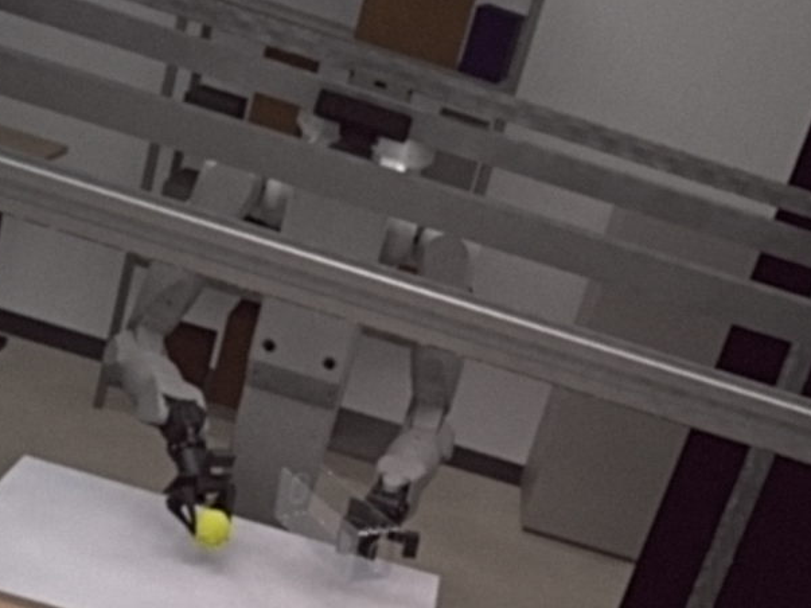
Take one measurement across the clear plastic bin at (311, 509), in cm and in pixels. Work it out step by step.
True span ~ 12.2 cm
Opposite edges: (310, 550), (360, 495)
Span in the image = sqrt((360 - 310)**2 + (550 - 495)**2) = 74 px
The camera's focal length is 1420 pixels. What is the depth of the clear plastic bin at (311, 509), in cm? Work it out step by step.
Depth = focal length * true span / span in the image = 1420 * 12.2 / 74 = 234.1 cm
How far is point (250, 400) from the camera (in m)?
2.81
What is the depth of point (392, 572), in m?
2.63
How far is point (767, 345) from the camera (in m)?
3.18
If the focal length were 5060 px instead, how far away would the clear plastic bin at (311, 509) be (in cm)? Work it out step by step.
Depth = focal length * true span / span in the image = 5060 * 12.2 / 74 = 834.2 cm
